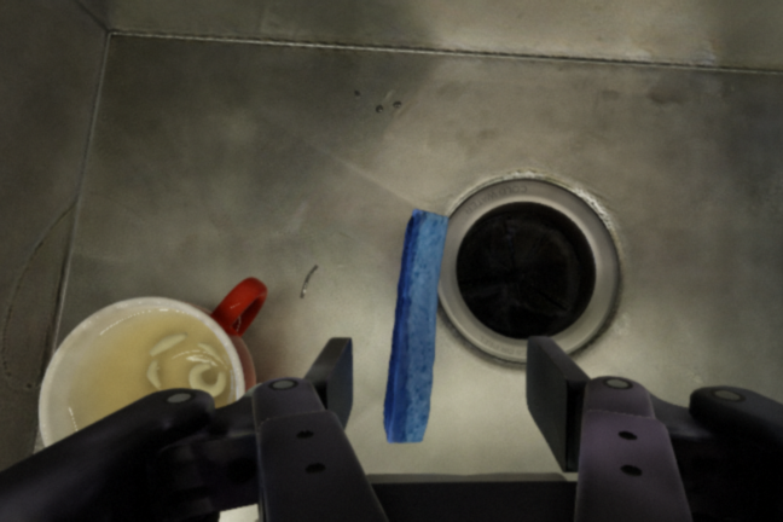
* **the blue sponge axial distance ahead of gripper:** 7.0 centimeters.
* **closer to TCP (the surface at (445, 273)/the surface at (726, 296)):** The surface at (445, 273).
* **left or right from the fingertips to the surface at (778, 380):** Right.
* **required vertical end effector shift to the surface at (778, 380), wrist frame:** Down 5.5 centimeters.
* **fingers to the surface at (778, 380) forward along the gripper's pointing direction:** 12.7 centimeters.
